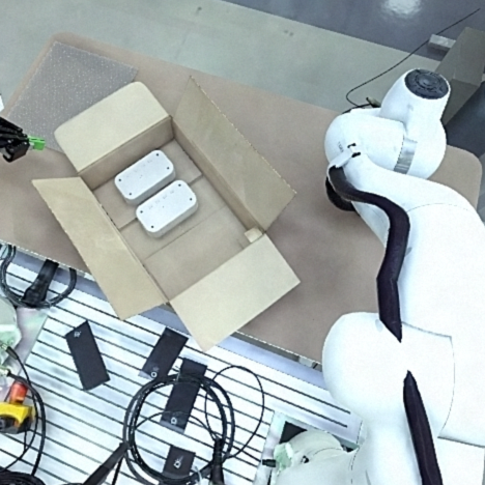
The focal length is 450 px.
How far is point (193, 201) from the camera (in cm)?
102.2
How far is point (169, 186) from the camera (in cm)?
103.8
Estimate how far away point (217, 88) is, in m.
1.193
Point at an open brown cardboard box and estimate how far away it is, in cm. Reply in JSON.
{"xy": [177, 266], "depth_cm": 101.4}
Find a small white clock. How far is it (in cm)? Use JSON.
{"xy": [167, 204], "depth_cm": 102.2}
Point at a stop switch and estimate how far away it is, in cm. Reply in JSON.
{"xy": [11, 416], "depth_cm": 96.9}
